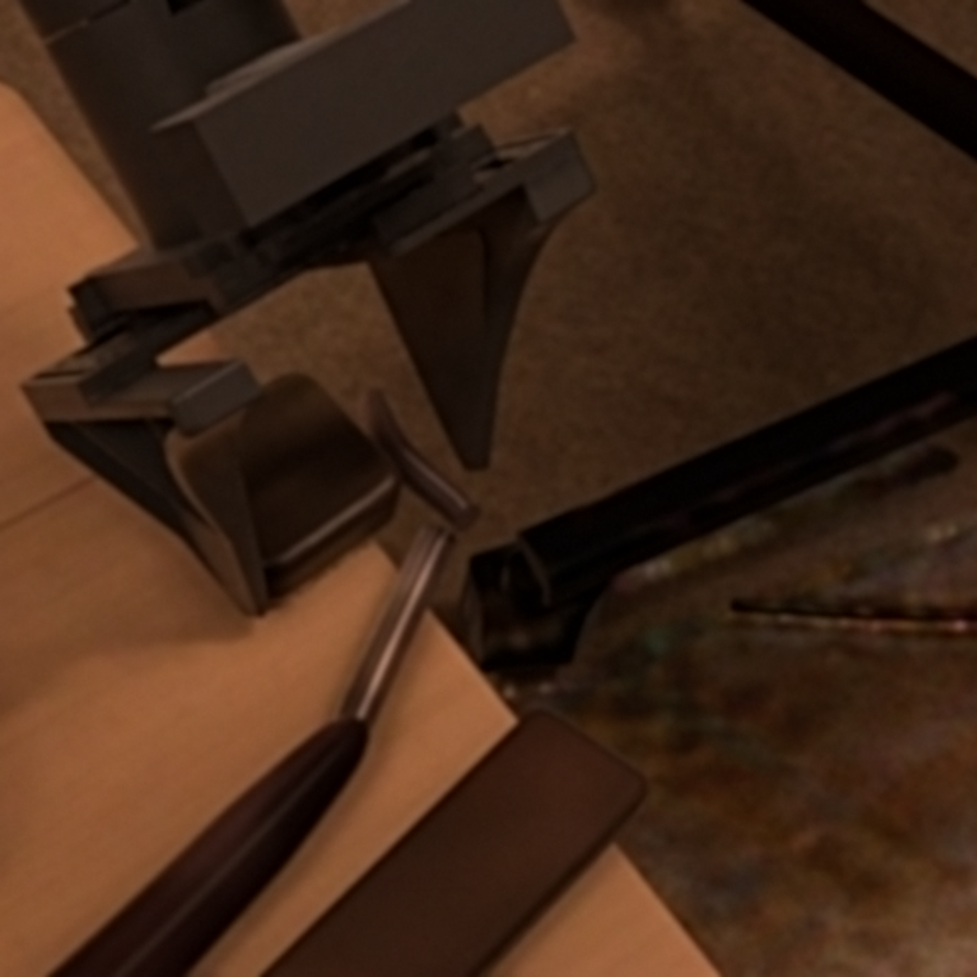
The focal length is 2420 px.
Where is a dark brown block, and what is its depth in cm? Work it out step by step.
Position in the image: (519, 794)
Opposite edges: (407, 831), (518, 944)
Apparent size = √((518 − 407)² + (944 − 831)²) = 158 px
Actual size ≈ 3.9 cm
Depth = focal length × actual size / apparent size = 2420 × 3.9 / 158 = 59.7 cm
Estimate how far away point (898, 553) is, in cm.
126.1
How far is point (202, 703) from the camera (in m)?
0.64
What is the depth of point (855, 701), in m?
1.21
